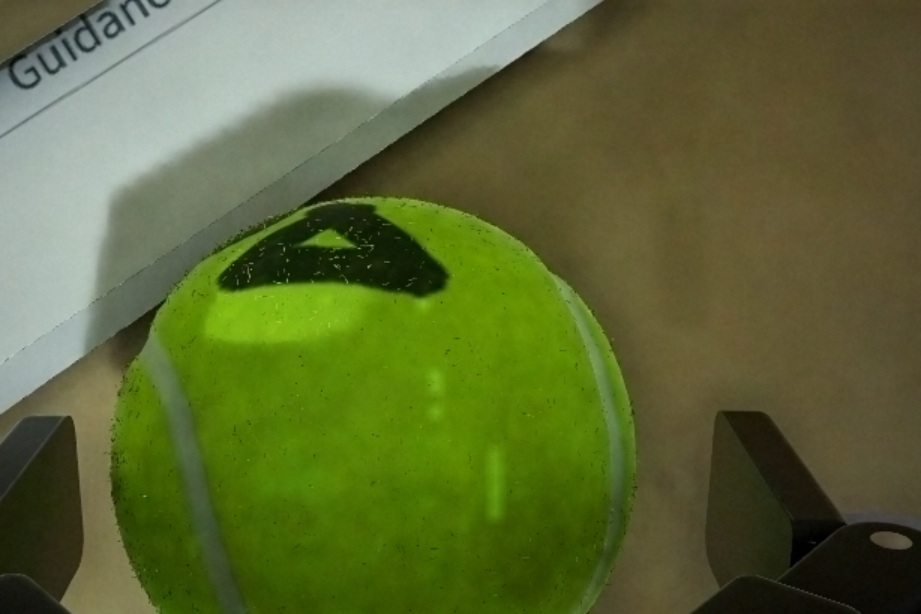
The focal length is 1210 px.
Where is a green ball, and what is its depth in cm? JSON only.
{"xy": [263, 434], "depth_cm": 12.7}
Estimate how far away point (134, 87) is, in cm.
19.4
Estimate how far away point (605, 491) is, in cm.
13.9
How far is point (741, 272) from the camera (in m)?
0.20
